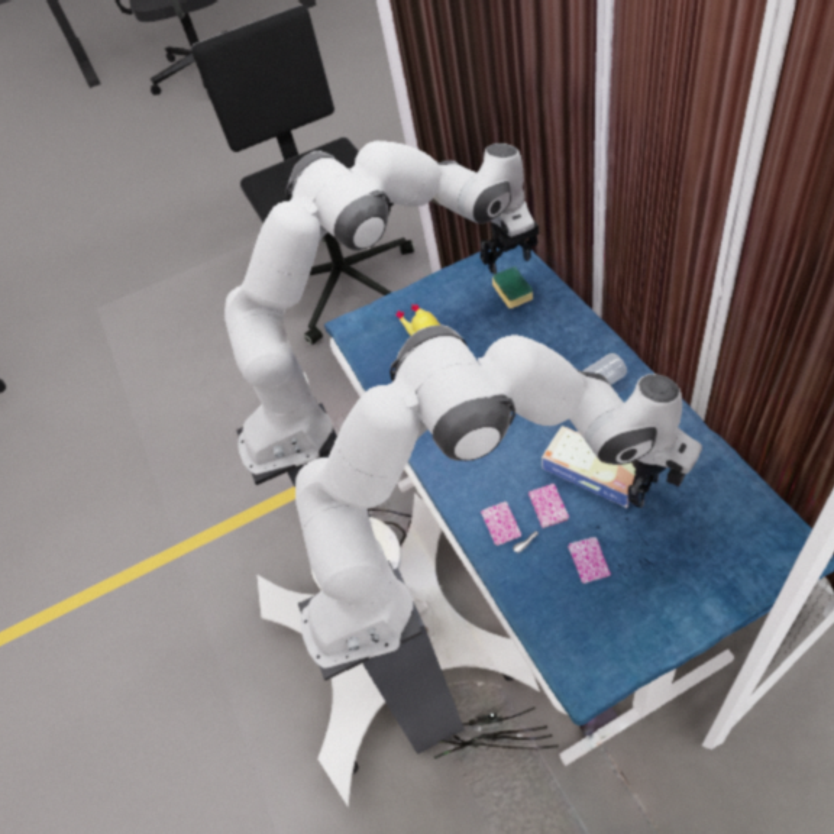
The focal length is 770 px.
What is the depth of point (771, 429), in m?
1.874
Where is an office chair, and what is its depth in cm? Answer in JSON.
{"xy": [267, 190], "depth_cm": 282.0}
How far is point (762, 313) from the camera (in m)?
1.660
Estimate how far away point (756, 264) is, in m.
1.586
